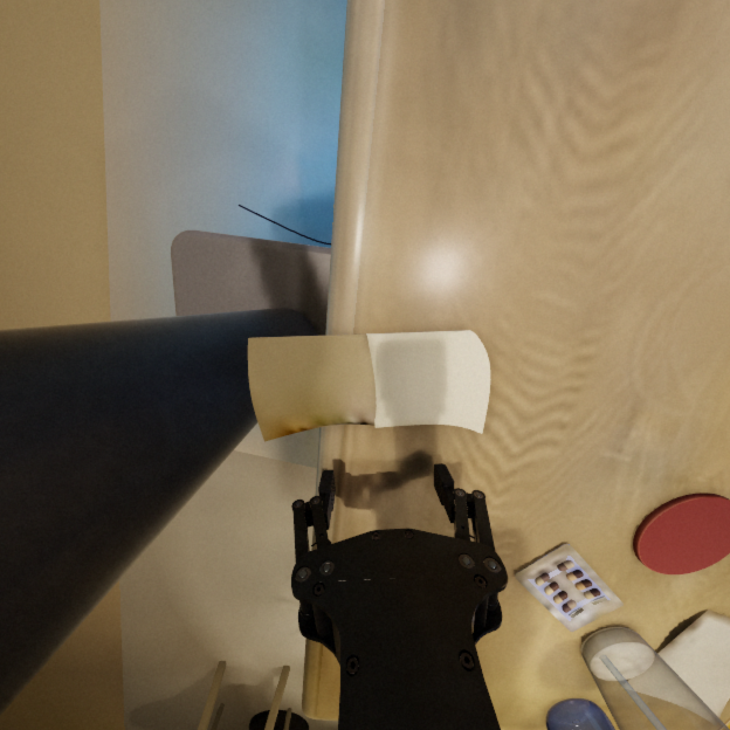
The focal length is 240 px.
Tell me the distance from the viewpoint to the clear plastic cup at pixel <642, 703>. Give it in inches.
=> 7.8
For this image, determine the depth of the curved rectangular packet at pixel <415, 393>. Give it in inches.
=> 6.7
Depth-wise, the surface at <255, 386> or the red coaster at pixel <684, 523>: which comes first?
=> surface at <255, 386>
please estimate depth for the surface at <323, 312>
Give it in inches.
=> 23.5
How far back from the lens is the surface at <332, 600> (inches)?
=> 3.5
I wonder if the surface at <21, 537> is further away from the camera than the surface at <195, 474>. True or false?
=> false
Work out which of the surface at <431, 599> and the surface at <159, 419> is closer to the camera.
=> surface at <431, 599>
